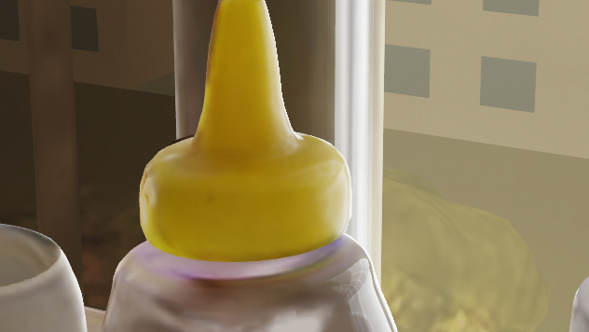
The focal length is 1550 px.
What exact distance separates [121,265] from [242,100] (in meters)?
0.058

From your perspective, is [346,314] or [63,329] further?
[63,329]

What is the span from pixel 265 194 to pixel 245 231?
0.010m

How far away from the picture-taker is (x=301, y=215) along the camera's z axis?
0.379 meters

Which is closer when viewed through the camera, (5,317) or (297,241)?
(297,241)

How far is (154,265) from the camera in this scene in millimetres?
403

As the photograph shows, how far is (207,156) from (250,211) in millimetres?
23

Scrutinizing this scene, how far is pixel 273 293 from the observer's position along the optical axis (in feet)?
1.262

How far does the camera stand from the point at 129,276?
1.317 ft

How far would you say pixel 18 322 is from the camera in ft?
1.388

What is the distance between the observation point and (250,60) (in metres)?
0.384

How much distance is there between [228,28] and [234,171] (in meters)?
0.035

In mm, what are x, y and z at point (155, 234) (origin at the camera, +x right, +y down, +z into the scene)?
(-35, 17, 392)

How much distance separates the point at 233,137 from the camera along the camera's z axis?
38.8 cm

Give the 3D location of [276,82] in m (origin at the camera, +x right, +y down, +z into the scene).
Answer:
(-0.005, -0.021, 0.391)

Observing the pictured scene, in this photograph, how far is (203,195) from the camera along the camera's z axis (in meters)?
0.378

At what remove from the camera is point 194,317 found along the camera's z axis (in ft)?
1.261

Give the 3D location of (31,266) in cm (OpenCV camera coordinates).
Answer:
(-8.1, 3.1, 47.6)

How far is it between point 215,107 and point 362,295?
0.060 metres
